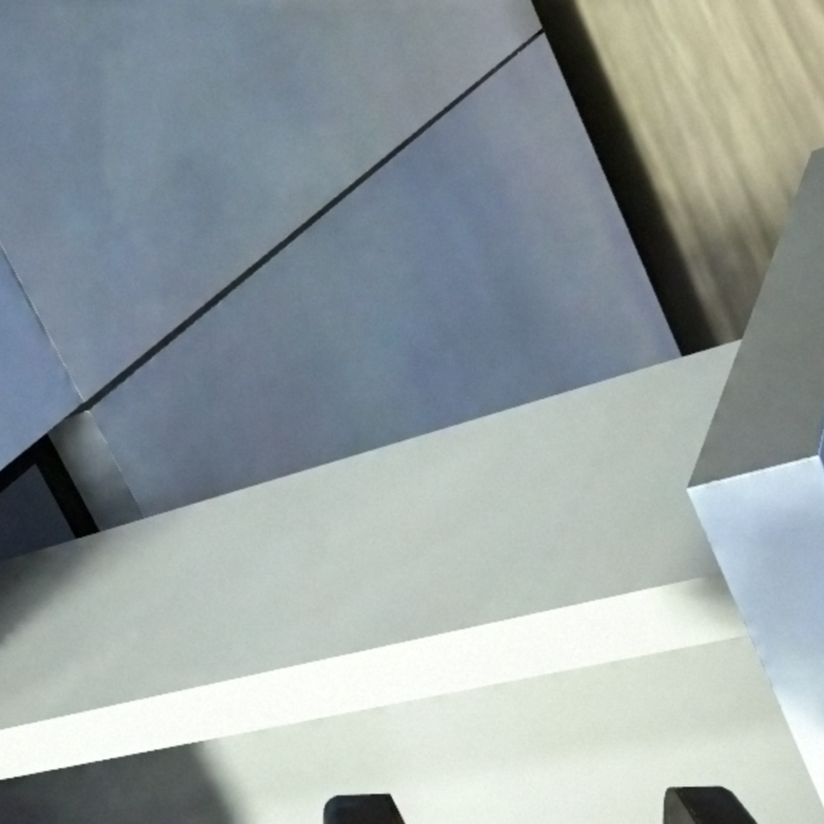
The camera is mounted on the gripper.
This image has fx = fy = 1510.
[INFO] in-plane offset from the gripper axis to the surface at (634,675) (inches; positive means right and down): 3, 2
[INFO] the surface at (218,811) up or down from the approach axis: down
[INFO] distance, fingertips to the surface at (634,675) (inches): 9
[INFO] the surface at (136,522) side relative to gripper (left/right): left
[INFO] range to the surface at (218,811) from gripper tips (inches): 12
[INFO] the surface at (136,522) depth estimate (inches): 17
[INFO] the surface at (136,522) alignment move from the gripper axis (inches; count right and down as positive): -2, 1
